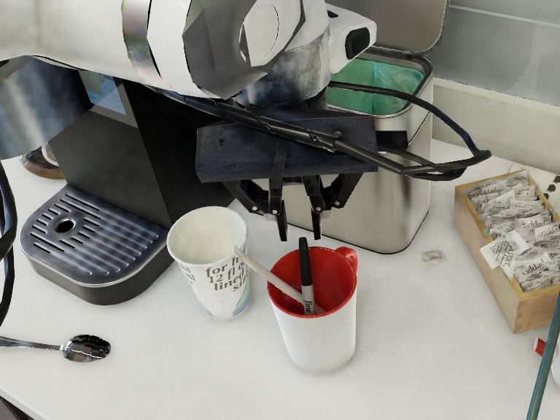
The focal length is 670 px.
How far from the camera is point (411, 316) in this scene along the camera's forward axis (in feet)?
2.481

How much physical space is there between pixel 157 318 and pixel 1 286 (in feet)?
0.747

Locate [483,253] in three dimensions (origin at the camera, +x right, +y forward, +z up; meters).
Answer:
(0.219, 0.723, -0.047)

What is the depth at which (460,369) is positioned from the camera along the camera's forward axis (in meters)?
0.703

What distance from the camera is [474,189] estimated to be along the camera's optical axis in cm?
78.8

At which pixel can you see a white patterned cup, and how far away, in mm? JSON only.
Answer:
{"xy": [194, 251], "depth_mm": 778}

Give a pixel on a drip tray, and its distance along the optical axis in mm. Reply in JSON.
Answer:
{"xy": [68, 246], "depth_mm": 846}

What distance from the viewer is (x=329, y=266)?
2.322 feet

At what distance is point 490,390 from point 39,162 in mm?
716

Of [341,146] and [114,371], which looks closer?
[341,146]

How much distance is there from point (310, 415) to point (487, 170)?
16.71 inches

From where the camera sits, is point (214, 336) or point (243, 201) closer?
point (243, 201)

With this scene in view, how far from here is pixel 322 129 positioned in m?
0.483

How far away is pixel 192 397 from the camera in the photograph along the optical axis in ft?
2.360

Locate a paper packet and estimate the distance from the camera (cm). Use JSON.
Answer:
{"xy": [437, 256], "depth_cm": 80.9}

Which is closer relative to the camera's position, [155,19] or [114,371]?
[155,19]

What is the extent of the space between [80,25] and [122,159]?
1.275 ft

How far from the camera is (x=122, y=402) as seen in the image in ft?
2.381

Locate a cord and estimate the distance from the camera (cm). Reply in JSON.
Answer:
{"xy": [549, 355], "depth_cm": 57.6}

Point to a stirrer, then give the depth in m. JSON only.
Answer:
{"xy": [273, 278], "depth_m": 0.670}

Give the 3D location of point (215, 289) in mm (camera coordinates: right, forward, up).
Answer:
(-70, 733, -86)

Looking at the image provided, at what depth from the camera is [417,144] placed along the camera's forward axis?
2.421ft
